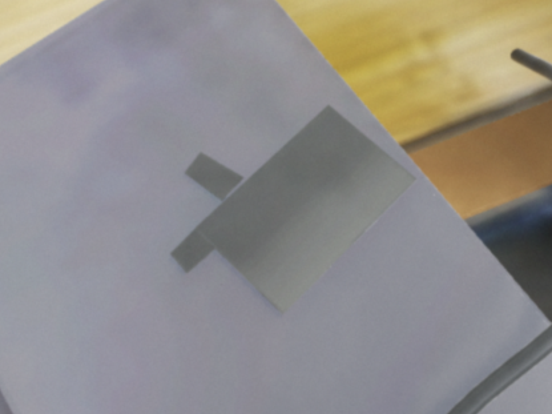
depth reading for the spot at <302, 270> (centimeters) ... 28
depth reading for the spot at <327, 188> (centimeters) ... 28
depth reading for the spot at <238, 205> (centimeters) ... 28
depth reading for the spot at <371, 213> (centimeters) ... 28
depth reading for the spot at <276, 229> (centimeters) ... 28
